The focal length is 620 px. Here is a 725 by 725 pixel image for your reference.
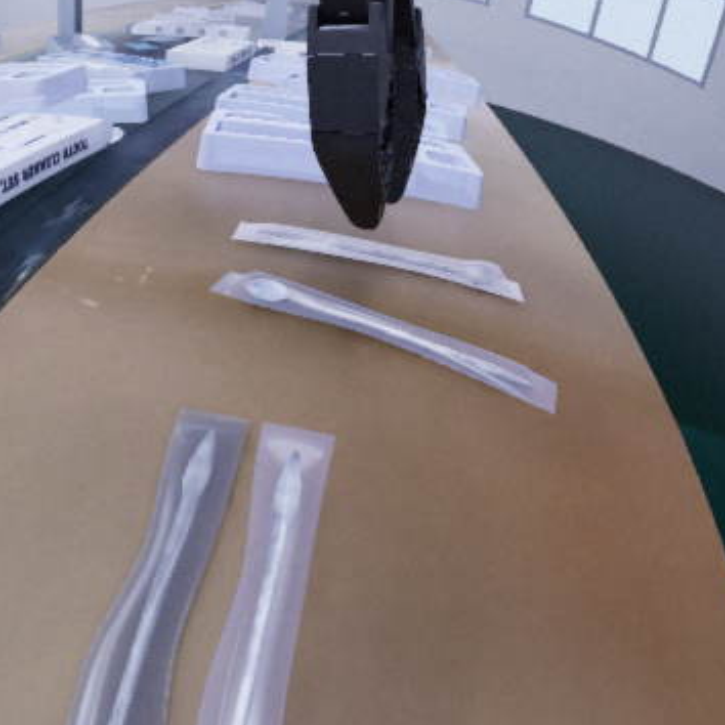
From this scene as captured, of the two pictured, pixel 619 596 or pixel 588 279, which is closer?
pixel 619 596

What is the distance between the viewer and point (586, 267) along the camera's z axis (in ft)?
1.589

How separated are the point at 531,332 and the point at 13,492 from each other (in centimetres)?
29.3

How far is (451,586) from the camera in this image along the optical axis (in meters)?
0.204

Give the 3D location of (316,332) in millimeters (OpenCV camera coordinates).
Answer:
(-23, -15, 312)

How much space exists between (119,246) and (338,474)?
214 mm

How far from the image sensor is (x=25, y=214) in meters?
0.376

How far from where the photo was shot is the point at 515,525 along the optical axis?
0.770ft

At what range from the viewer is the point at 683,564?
9.45 inches

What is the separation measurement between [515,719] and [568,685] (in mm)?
26

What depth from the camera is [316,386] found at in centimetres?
27.7

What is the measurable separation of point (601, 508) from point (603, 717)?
0.328ft

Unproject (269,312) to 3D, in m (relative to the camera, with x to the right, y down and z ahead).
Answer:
(-0.048, -0.027, 0.319)

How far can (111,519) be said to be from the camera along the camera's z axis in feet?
0.636

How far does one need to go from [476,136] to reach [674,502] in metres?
0.632

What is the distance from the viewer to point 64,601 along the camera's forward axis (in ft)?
0.538

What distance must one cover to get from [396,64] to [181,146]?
32.1cm

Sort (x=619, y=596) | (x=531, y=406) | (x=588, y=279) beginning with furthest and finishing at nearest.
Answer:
(x=588, y=279), (x=531, y=406), (x=619, y=596)

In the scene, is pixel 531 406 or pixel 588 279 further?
pixel 588 279

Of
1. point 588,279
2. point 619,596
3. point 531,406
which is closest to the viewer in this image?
point 619,596

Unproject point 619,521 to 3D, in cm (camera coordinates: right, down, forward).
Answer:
(11.6, 6.4, 25.2)

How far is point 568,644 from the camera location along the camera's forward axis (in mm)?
194
